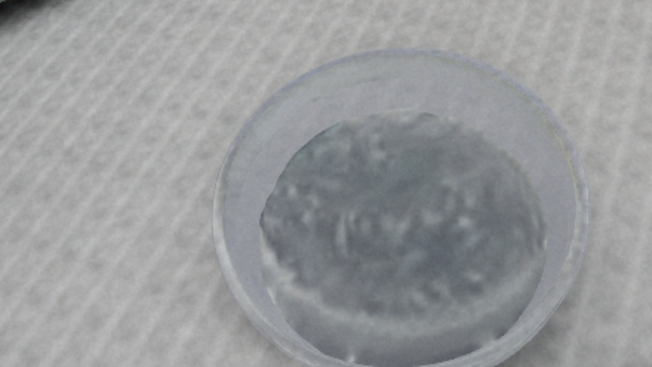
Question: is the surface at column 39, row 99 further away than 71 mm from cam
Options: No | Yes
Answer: Yes

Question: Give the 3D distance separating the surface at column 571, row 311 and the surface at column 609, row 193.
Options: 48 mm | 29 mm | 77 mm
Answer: 29 mm

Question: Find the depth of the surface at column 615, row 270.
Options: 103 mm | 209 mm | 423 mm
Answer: 103 mm

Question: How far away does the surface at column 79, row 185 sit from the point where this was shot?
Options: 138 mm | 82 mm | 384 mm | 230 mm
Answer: 138 mm

